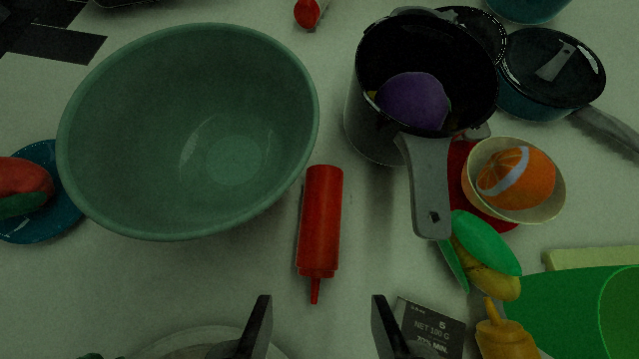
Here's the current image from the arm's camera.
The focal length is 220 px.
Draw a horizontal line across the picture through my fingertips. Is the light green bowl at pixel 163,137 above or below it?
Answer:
above
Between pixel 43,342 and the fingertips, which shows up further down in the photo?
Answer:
pixel 43,342
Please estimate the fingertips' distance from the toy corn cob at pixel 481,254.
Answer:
12.9 cm
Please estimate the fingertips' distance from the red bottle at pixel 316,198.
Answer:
8.0 cm
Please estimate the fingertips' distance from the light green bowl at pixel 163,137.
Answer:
19.6 cm
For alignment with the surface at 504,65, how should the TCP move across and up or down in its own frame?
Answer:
right 20.3 cm and up 17.8 cm
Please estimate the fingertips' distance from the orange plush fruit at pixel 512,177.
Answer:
17.5 cm
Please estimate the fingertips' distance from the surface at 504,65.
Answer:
30.6 cm
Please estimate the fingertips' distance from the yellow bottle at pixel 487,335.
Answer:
13.8 cm
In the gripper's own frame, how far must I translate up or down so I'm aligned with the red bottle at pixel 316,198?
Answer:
up 4.5 cm
